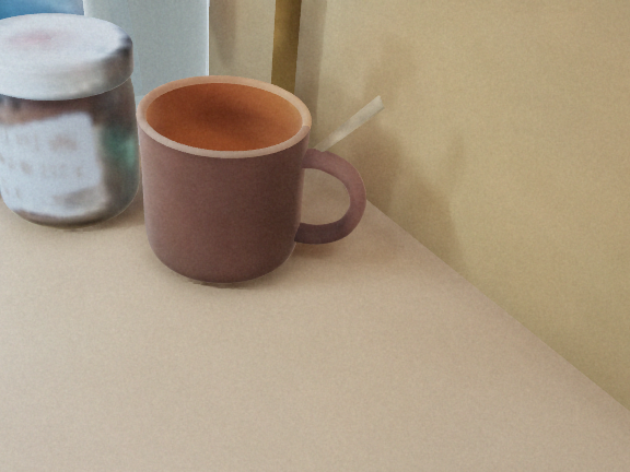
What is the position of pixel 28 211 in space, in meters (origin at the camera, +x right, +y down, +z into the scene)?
(-0.170, -0.015, 0.425)

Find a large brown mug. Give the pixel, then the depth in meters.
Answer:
(209,202), 0.366 meters

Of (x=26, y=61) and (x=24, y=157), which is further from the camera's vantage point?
(x=24, y=157)

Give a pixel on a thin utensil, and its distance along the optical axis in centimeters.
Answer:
(358,120), 37.7 centimeters

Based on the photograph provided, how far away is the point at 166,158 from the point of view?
358 mm

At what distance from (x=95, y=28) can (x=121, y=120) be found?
2.29 inches

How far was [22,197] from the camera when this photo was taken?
419mm

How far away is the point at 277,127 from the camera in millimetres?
425

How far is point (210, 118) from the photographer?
431 mm

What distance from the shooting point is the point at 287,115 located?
0.414m

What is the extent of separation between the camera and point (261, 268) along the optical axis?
402 millimetres

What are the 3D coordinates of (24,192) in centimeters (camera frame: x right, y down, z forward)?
(-16.9, -2.5, 41.7)

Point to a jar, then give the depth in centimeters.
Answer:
(53, 148), 39.7 centimeters

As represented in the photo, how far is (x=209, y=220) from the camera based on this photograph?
0.372 meters

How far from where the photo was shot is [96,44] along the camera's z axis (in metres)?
0.404

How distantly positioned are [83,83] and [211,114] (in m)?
0.078

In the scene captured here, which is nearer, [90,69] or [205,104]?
[90,69]

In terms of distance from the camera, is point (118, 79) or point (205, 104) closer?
point (118, 79)

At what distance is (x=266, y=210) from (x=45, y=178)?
0.435 feet
